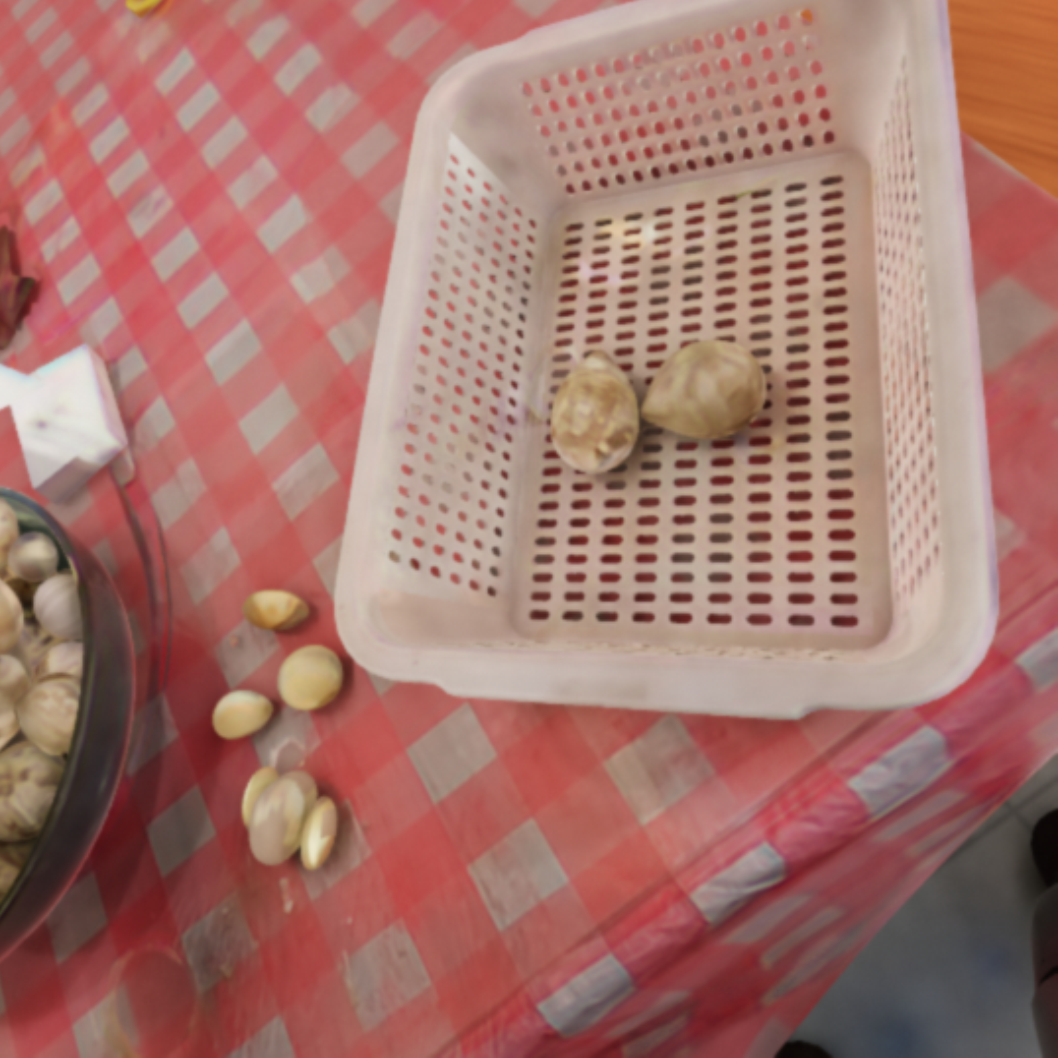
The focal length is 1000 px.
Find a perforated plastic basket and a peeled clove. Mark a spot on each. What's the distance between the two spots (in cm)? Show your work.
Perforated plastic basket: pixel (470, 117), depth ~ 50.0 cm
Peeled clove: pixel (238, 714), depth ~ 49.8 cm
Gap in the image plane ~ 32.0 cm
Depth gap = 50.0 - 49.8 = 0.2 cm
Straight-line distance = sqrt(gap in the image plane**2 + depth gap**2) = sqrt(32.0**2 + 0.2**2) = 32.0 cm
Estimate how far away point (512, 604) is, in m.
0.460
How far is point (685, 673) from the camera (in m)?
0.322
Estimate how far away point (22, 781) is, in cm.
44.6
